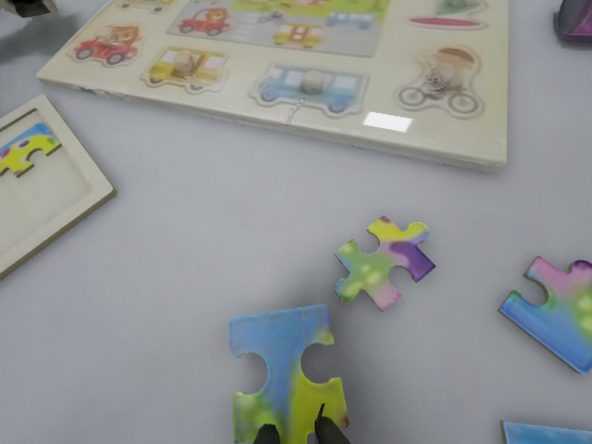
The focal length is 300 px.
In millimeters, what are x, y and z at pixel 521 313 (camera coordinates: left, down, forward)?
(-84, 32, 122)

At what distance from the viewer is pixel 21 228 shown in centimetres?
15.2

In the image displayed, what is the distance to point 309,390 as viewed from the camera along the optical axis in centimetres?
8.7

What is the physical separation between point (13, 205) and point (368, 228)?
187mm

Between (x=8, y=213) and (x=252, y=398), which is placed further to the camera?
(x=8, y=213)

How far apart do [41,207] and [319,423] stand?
171 millimetres

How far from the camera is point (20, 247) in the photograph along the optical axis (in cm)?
14.6

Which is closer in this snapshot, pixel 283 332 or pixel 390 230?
pixel 283 332

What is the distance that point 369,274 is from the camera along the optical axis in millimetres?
131

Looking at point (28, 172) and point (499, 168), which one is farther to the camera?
point (28, 172)

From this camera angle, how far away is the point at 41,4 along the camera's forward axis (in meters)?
0.196

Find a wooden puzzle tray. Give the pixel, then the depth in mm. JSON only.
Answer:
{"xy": [15, 223], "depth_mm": 154}

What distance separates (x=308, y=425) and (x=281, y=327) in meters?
0.024

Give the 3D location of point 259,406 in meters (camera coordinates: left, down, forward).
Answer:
(0.010, 0.047, 0.086)

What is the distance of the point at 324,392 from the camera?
87 mm

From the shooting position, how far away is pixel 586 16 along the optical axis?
15.7cm

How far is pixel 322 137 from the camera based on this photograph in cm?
16.0

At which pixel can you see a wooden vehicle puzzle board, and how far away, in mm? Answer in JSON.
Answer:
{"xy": [424, 48], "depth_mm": 162}
